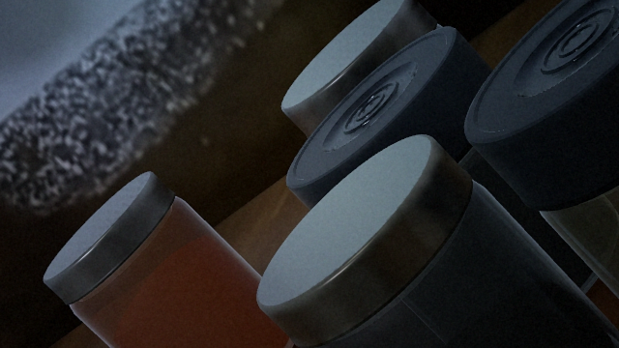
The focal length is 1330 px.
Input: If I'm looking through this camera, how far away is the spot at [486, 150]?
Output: Approximately 35.0 centimetres.
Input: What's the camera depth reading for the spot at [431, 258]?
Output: Approximately 36.0 centimetres.
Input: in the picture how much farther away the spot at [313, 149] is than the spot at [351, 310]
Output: Approximately 11.5 centimetres.
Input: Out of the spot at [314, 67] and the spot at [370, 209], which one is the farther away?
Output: The spot at [314, 67].
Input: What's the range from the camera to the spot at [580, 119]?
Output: Approximately 32.5 centimetres.
